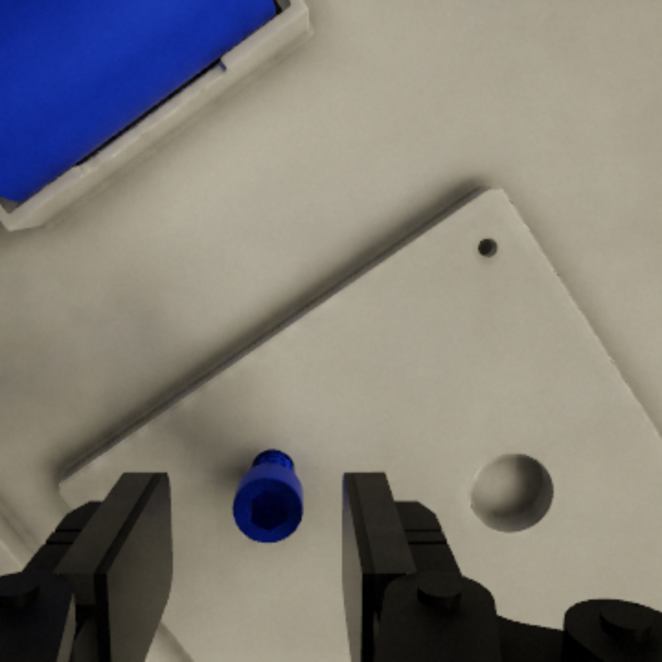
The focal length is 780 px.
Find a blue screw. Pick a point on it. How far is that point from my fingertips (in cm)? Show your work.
Where the fingertips would meet: pixel (254, 543), depth ≈ 12.4 cm
Blue screw: pixel (260, 502), depth ≈ 14.5 cm
Ahead = object depth - fingertip depth = 14.5 - 12.4 = 2.1 cm
Right of the fingertips ≈ 0.0 cm
Down from the fingertips ≈ -0.2 cm
Total distance = sqrt(ahead^2 + right^2 + down^2) = sqrt(2.1^2 + 0.0^2 + (-0.2)^2) = 2.1 cm
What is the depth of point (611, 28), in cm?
15.1
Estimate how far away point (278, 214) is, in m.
0.16
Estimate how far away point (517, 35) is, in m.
0.15
